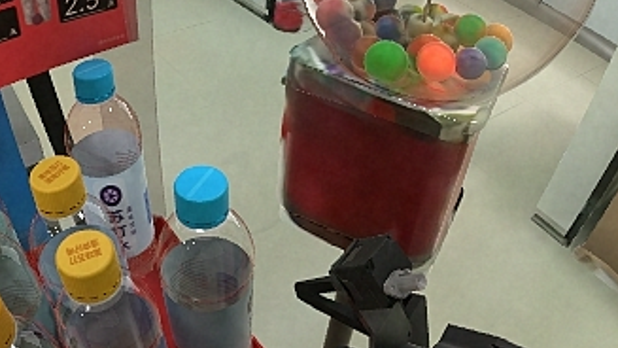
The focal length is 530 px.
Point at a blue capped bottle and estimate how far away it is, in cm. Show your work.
Location: (210, 324)
Edges: (164, 304), (253, 298)
Apparent span = √((253 − 164)² + (304 − 298)²) = 89 px
Real span ≈ 5.6 cm
Distance = focal length × real span ÷ apparent span = 530 × 5.6 ÷ 89 = 33.3 cm
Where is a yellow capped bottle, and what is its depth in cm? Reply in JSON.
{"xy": [108, 347], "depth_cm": 24.2}
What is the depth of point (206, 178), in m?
0.267
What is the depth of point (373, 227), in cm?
49.4
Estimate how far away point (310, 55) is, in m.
0.418
